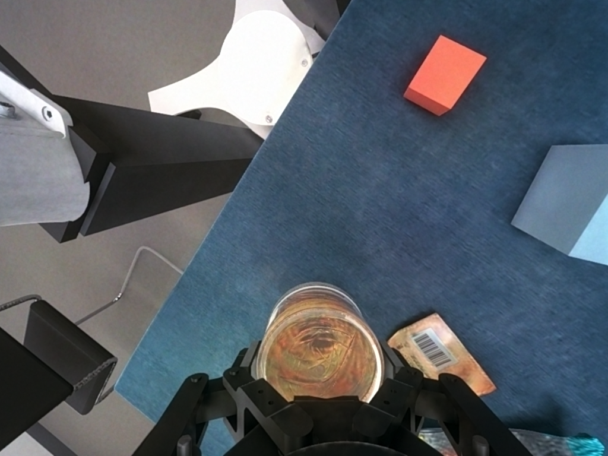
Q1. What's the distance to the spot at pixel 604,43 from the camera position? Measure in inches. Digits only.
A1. 6.8

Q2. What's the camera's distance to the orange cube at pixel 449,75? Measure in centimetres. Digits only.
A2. 17.3

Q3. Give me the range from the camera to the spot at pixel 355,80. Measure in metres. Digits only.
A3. 0.219

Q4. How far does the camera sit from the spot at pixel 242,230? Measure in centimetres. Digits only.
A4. 29.5

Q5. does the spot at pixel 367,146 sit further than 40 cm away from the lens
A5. No.

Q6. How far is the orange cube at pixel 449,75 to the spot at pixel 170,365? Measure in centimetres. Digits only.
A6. 52.3

